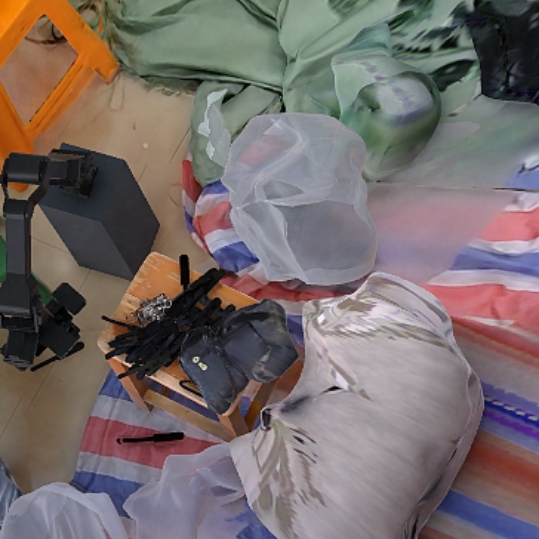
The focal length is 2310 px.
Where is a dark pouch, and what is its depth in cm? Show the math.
Position in the image: (227, 353)
Edges: (179, 384), (289, 334)
Span in the image = √((289 − 179)² + (384 − 334)²) = 121 px
Physical span ≈ 23.7 cm
Depth = focal length × physical span / span in the image = 2310 × 23.7 / 121 = 452.5 cm
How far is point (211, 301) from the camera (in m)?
4.56
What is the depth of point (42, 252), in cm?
507.1
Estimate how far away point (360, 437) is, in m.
4.49
